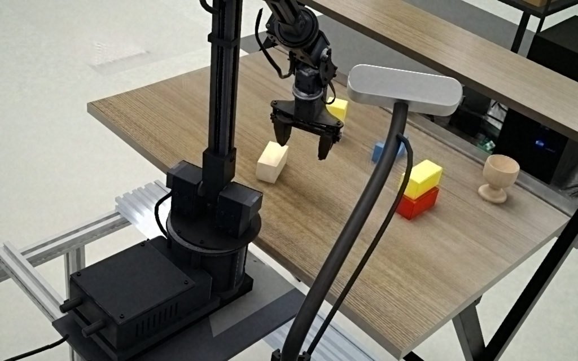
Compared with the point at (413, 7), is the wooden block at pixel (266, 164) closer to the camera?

yes

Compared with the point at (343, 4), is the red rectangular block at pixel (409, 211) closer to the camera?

yes

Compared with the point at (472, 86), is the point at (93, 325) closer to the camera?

yes

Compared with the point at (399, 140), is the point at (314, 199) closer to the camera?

no

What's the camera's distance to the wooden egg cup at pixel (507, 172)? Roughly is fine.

41 inches

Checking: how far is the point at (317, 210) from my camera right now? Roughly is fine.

40 inches

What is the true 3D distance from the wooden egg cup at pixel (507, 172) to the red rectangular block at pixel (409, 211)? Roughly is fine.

6 inches

